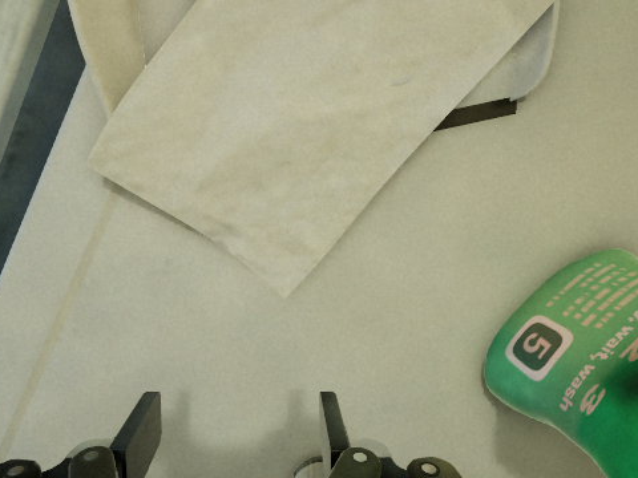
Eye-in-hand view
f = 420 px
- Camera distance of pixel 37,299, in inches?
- 10.4 inches
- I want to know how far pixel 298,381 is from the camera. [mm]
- 287 millimeters
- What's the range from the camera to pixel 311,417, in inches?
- 11.5 inches
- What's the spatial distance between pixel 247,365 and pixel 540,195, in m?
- 0.220 meters
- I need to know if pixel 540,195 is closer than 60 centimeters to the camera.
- Yep
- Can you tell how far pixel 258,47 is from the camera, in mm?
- 242 millimeters
